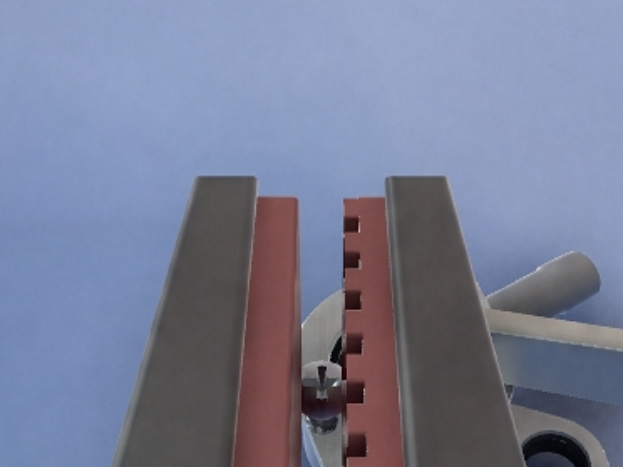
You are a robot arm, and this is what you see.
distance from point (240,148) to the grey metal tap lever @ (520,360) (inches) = 2.4
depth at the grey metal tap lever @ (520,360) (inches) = 3.9
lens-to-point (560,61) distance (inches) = 6.2
